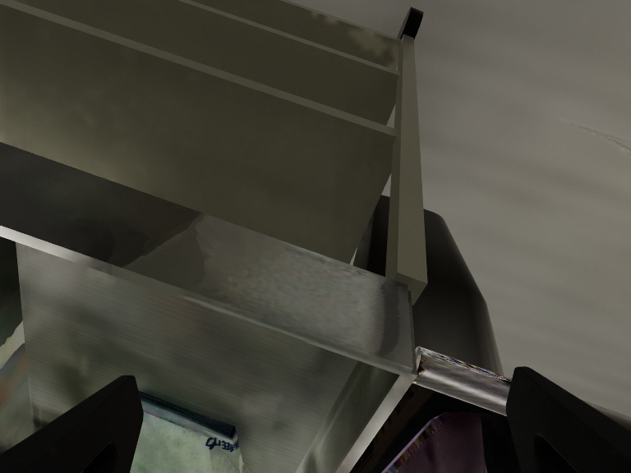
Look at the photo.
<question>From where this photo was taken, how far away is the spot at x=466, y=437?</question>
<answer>The scene depth at the spot at x=466, y=437 is 0.699 m.</answer>
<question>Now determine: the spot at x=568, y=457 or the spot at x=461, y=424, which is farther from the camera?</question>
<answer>Checking the spot at x=568, y=457 against the spot at x=461, y=424, the farther from the camera turns out to be the spot at x=461, y=424.</answer>
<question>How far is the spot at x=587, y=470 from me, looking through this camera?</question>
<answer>The z-distance from the camera to the spot at x=587, y=470 is 0.080 m.</answer>
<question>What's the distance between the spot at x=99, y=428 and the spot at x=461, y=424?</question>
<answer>The spot at x=461, y=424 lies at a distance from the spot at x=99, y=428 of about 0.719 m.</answer>
